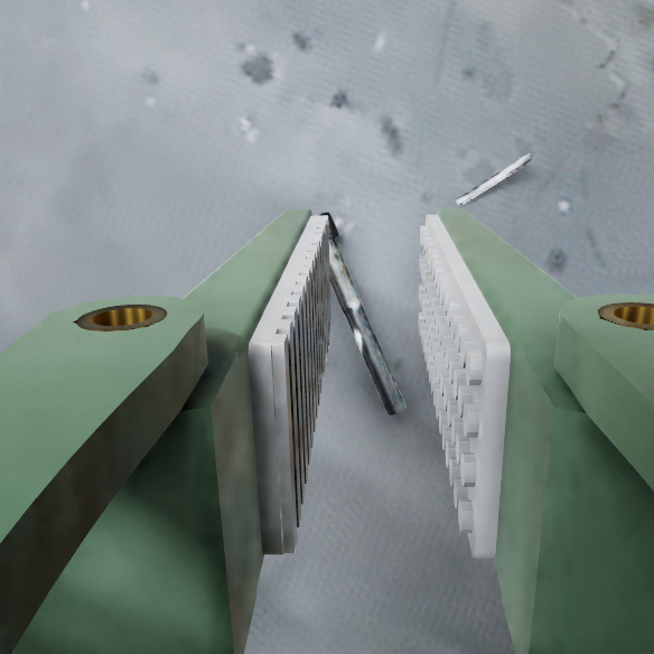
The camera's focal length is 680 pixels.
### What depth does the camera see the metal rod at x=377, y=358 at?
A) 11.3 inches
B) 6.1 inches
B

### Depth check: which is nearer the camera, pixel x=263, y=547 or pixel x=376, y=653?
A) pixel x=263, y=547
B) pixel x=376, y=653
A

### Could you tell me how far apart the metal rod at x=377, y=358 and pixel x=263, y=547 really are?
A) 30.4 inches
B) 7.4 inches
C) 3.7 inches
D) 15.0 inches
C

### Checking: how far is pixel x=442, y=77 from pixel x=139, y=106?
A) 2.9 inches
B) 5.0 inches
A

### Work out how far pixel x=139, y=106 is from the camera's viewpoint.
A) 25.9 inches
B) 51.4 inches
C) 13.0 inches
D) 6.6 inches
D

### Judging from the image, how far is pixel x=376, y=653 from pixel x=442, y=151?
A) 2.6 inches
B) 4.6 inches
B

